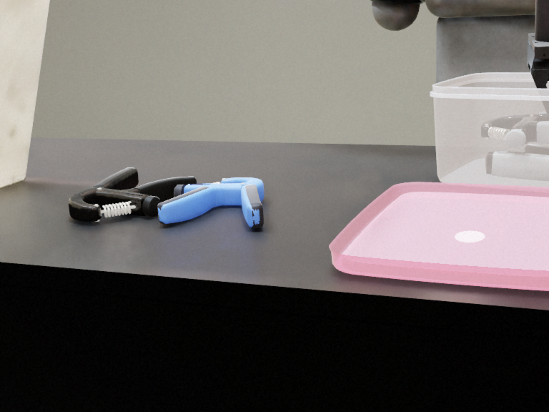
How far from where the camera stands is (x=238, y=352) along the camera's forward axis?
0.620m

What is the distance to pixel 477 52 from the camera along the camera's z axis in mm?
1244

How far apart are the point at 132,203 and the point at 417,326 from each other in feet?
1.148

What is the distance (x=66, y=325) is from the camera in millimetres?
674

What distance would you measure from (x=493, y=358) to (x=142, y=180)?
548 mm

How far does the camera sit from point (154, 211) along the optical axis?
793 millimetres

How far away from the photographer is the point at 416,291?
22.06 inches

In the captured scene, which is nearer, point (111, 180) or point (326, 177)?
point (111, 180)

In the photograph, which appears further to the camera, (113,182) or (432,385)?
(113,182)

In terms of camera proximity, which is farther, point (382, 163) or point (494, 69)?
point (494, 69)

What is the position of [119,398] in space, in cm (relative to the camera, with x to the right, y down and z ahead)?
(-13.2, 16.3, 67.2)

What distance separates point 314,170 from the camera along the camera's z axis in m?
0.993

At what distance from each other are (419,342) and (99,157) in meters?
0.710

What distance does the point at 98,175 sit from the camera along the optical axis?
1.017 m

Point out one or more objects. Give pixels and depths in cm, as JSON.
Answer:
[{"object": "pink box lid", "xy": [460, 249], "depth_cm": 64.9}]

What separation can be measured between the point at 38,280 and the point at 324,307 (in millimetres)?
250

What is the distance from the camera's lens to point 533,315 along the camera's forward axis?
522 mm

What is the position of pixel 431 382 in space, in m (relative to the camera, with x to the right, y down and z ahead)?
(0.113, 0.126, 0.568)
